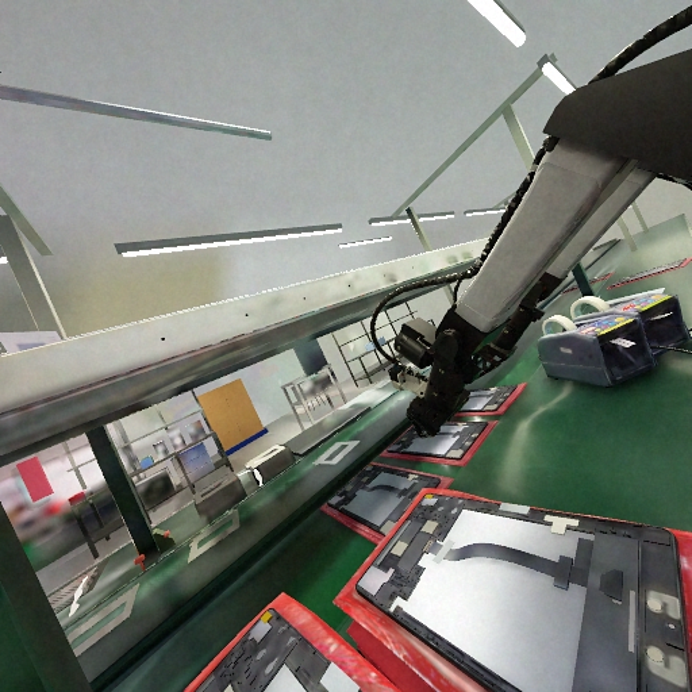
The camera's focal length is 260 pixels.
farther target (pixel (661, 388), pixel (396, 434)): pixel (396, 434)
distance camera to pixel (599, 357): 22.3 inches
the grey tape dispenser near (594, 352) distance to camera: 22.5 inches
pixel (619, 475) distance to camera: 14.8 inches
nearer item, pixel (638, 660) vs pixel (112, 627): pixel (638, 660)
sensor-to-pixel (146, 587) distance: 25.6 inches
